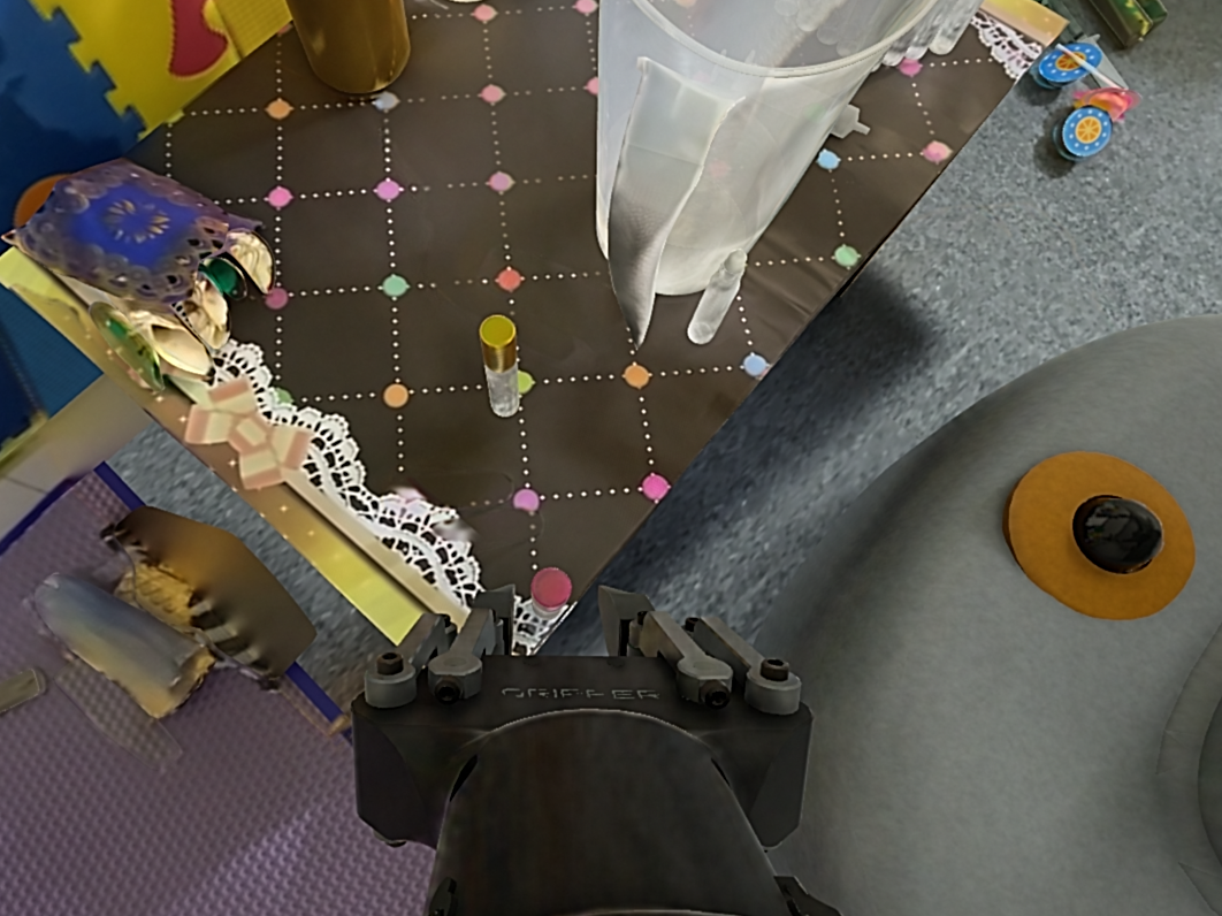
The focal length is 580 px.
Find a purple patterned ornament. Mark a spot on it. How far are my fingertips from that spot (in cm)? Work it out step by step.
Where the fingertips would meet: pixel (556, 592), depth ≈ 23.4 cm
Purple patterned ornament: pixel (121, 206), depth ≈ 34.0 cm
Forward = object depth - fingertip depth = 34.0 - 23.4 = 10.6 cm
Right of the fingertips ≈ -24.8 cm
Down from the fingertips ≈ -21.6 cm
Distance = sqrt(forward^2 + right^2 + down^2) = sqrt(10.6^2 + (-24.8)^2 + (-21.6)^2) = 34.6 cm
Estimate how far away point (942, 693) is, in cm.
30.6
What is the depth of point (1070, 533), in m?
0.313
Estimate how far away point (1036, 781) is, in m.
0.290
